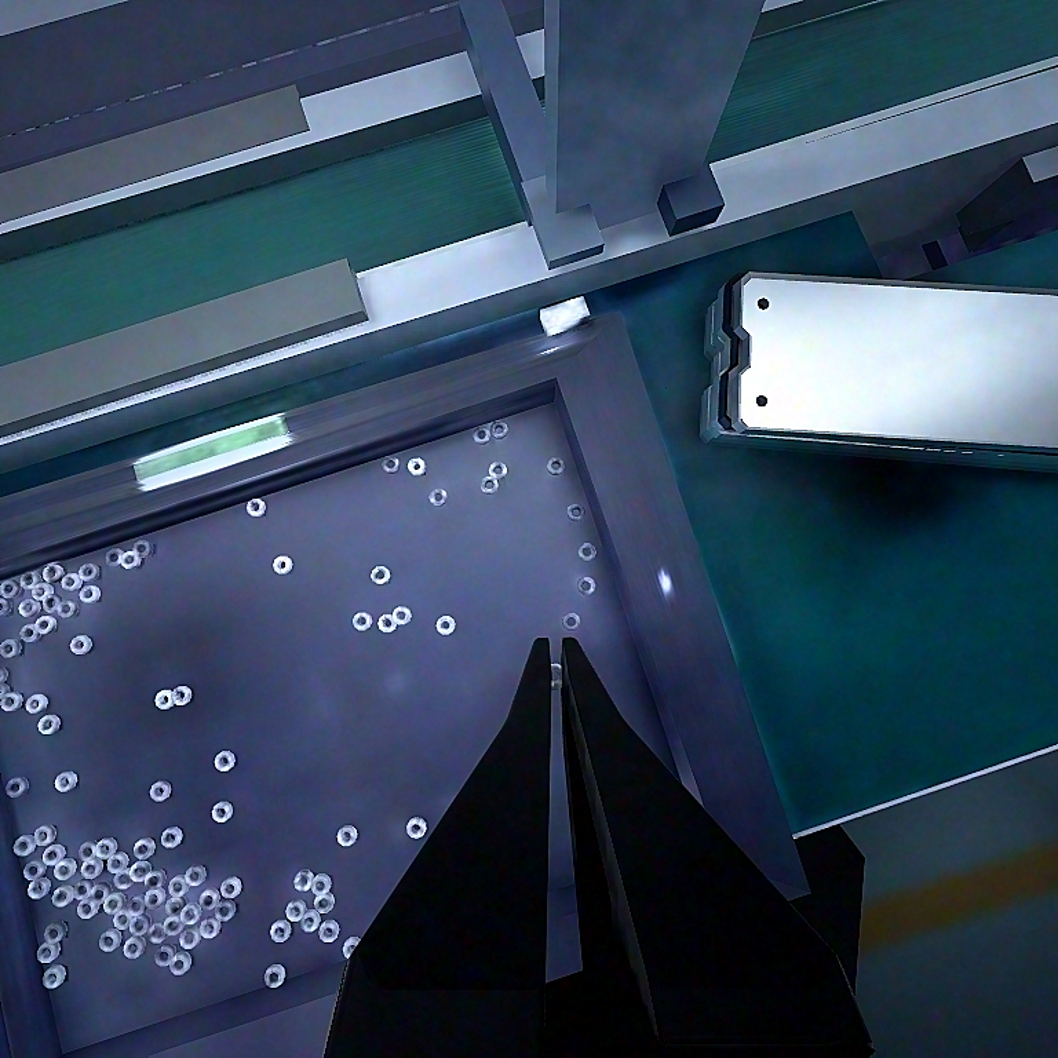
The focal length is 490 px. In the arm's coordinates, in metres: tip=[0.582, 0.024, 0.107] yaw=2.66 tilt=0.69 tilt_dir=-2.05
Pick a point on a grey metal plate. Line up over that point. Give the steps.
Grey metal plate: at (934, 369)
Where the gripper would land: (547, 631)
Offset right in the image ≈ 0.121 m
Offset up in the image ≈ 0.084 m
Image right, in the arm's axes = (cos(yaw), sin(yaw)) = (cos(2.66), sin(2.66)) = (-0.886, 0.463)
Image up, in the arm's axes = (-sin(yaw), cos(yaw)) = (-0.463, -0.886)
Move = offset right × image right + offset up × image up = 0.121 × (-0.886, 0.463) + 0.084 × (-0.463, -0.886) = (-0.146, -0.018) m
New position = tip + move = (0.582, 0.024) + (-0.146, -0.018) = (0.436, 0.006) m
Distance to move = √((-0.146)² + (-0.018)²) = 0.147 m
Already lined up (within 0.02 m)? 0.147 ≥ 0.02, so no
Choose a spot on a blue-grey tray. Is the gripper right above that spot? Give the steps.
Blue-grey tray: at (280, 671)
Where the gripper would land: (547, 631)
Offset right in the image ≈ -0.092 m
Offset up in the image ≈ -0.014 m
Image right, in the arm's axes = (cos(yaw), sin(yaw)) = (cos(2.66), sin(2.66)) = (-0.886, 0.463)
Image up, in the arm's axes = (-sin(yaw), cos(yaw)) = (-0.463, -0.886)
Move = offset right × image right + offset up × image up = -0.092 × (-0.886, 0.463) + (-0.014) × (-0.463, -0.886) = (0.088, -0.030) m
New position = tip + move = (0.582, 0.024) + (0.088, -0.030) = (0.670, -0.006) m
Distance to move = √(0.088² + (-0.030)²) = 0.093 m
Lined up (within 0.02 m)? 0.093 ≥ 0.02, so no
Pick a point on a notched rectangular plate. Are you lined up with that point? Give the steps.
Notched rectangular plate: at (729, 305)
Where the gripper would land: (547, 631)
Offset right in the image ≈ 0.059 m
Offset up in the image ≈ 0.108 m
Image right, in the arm's axes = (cos(yaw), sin(yaw)) = (cos(2.66), sin(2.66)) = (-0.886, 0.463)
Image up, in the arm's axes = (-sin(yaw), cos(yaw)) = (-0.463, -0.886)
Move = offset right × image right + offset up × image up = 0.059 × (-0.886, 0.463) + 0.108 × (-0.463, -0.886) = (-0.102, -0.068) m
New position = tip + move = (0.582, 0.024) + (-0.102, -0.068) = (0.480, -0.044) m
Distance to move = √((-0.102)² + (-0.068)²) = 0.123 m
Lined up (within 0.02 m)? 0.123 ≥ 0.02, so no
